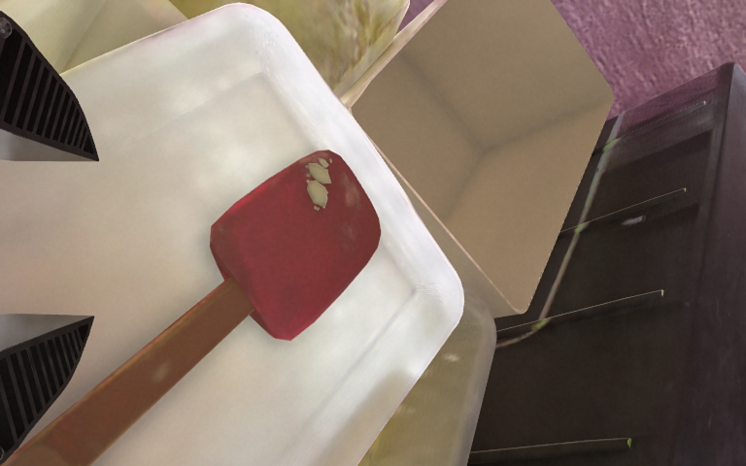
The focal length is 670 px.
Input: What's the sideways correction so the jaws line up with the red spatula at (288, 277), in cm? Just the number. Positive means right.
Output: 4.2
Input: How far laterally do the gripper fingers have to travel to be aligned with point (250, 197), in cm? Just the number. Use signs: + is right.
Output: 2.6
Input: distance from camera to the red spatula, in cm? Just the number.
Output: 27.9
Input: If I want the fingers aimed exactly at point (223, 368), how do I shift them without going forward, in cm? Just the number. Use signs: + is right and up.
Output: 2.1, -5.2
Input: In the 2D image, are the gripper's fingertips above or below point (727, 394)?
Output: above
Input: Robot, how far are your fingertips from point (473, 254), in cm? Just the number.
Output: 38.8
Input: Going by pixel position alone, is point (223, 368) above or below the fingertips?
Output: below
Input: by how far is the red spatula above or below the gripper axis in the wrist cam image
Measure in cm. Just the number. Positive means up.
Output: -1.8
